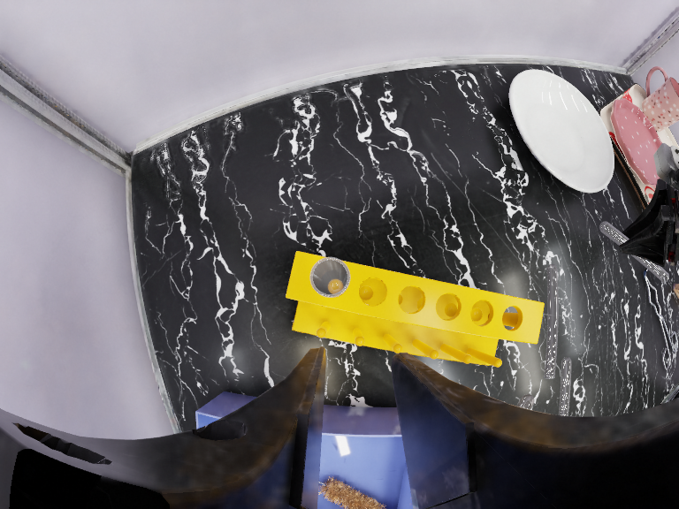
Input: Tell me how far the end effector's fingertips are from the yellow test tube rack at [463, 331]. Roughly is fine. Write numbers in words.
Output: fifteen centimetres
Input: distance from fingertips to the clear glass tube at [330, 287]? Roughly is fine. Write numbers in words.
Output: twenty centimetres
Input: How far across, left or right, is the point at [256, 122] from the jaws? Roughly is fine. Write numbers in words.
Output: twelve centimetres to the left
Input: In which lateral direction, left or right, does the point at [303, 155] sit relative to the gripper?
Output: left
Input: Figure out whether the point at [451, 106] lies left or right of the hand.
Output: right
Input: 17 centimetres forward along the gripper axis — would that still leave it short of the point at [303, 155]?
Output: yes
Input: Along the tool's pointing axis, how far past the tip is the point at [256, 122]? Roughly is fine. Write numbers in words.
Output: thirty-two centimetres
